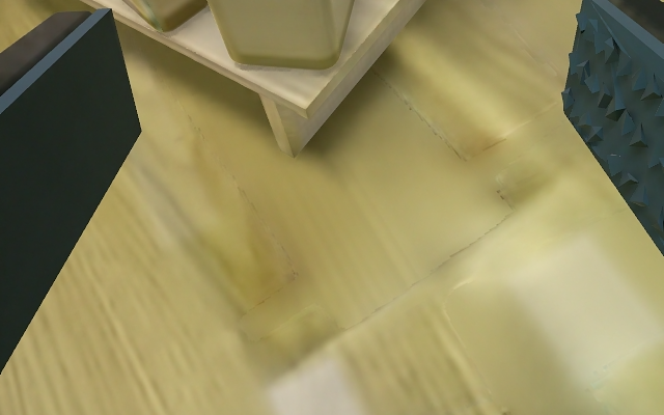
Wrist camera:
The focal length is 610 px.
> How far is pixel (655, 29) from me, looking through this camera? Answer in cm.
7.2 cm.
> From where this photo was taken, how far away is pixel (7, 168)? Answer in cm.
6.1 cm.
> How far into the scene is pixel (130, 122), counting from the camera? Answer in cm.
9.5 cm.
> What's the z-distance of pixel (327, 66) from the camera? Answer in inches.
8.8 in.
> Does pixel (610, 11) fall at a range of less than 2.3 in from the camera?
No.
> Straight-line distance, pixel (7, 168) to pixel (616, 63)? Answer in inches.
2.8 in.
